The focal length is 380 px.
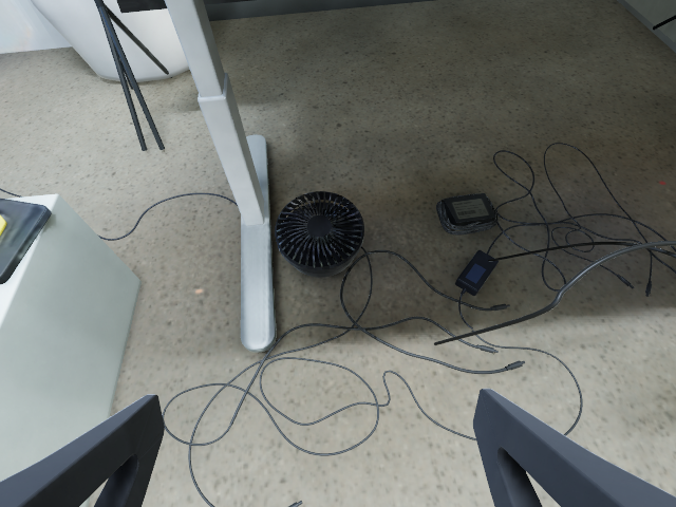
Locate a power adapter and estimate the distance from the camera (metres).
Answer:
(477, 210), 0.949 metres

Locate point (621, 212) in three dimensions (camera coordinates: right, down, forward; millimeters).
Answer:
(718, -103, 971)

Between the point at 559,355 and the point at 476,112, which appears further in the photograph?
the point at 476,112

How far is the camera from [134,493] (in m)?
0.091

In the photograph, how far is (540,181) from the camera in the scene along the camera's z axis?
1038mm

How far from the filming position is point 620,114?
1.180 meters

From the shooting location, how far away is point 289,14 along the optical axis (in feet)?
5.262

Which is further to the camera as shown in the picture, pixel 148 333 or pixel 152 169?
pixel 152 169

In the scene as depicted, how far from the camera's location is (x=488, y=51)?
1397mm

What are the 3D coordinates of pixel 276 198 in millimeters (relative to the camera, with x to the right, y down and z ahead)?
(-171, -152, 1031)

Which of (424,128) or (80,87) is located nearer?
(424,128)

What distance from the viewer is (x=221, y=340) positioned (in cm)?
80.9

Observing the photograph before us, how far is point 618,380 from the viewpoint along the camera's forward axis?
29.36 inches

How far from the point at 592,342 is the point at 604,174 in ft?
1.692

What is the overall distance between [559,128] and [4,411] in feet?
4.678

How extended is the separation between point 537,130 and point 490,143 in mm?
157

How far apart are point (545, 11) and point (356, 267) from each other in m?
1.442

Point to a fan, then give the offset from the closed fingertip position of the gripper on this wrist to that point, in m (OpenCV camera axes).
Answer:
(332, 240), offset (-0.008, -0.073, 0.734)

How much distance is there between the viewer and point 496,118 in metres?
1.186
